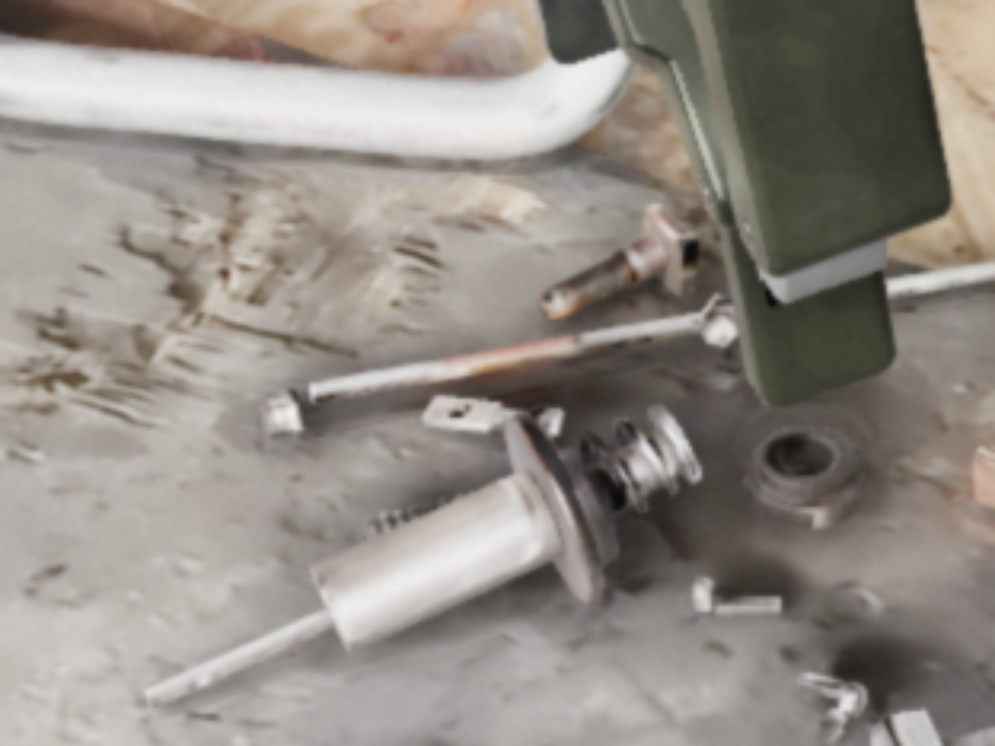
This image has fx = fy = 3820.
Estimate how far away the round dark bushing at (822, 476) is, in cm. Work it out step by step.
True size ≈ 2.5 cm
Opposite edges: (746, 476), (870, 476)
Apparent size = 870 - 746 = 124 px
Depth = focal length × true size / apparent size = 3820 × 2.5 / 124 = 77.0 cm
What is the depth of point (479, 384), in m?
0.810
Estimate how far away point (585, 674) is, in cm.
74.4
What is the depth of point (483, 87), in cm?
85.9
